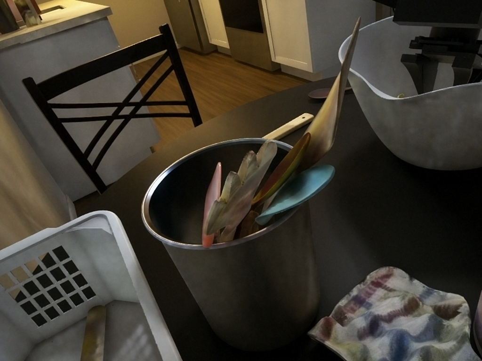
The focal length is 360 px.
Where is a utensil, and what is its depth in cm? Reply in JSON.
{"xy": [240, 184], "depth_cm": 15.1}
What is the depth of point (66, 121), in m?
1.007
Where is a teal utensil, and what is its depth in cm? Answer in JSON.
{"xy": [288, 192], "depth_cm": 26.6}
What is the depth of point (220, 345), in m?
0.353
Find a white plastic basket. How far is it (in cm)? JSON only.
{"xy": [93, 259], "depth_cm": 39.5}
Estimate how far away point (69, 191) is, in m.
2.041
